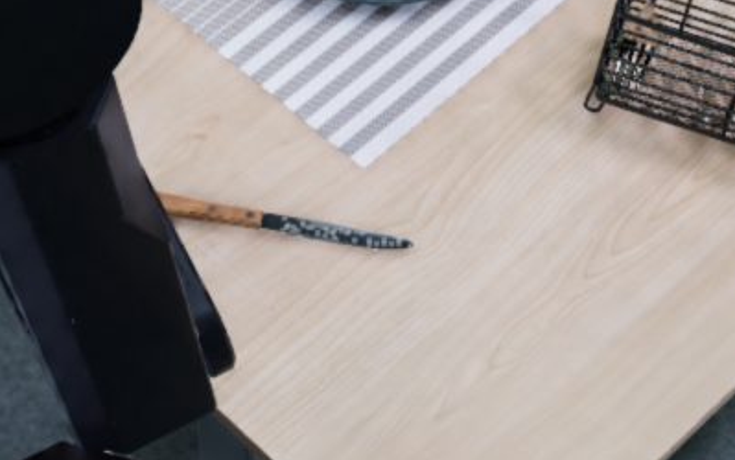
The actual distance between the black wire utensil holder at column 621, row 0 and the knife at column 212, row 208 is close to 0.31 meters.
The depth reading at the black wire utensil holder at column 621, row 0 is 1.41 meters.
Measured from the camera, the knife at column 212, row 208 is 1.45 meters away.
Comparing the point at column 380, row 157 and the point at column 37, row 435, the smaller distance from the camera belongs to the point at column 380, row 157.
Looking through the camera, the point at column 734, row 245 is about 1.46 meters away.
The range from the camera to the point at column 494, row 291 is 1.43 meters.
